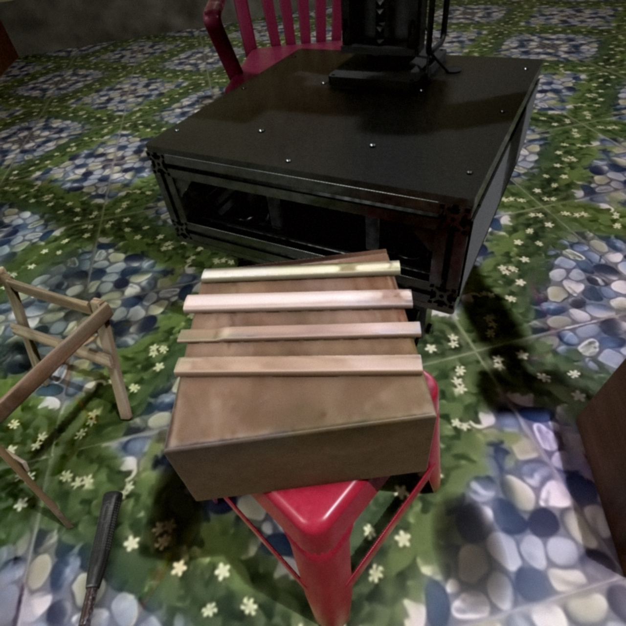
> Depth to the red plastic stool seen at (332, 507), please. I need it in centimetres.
About 42.5 centimetres.
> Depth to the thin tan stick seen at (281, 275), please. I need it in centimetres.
About 50.6 centimetres.
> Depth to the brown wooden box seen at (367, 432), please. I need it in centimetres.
About 37.7 centimetres.
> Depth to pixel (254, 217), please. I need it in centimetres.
About 82.3 centimetres.
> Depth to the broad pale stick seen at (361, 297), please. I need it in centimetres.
About 46.6 centimetres.
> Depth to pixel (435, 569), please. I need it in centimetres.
About 61.0 centimetres.
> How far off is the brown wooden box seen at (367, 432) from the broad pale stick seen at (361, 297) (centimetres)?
About 14.8 centimetres.
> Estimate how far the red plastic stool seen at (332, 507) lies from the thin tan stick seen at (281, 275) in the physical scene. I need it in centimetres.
About 24.9 centimetres.
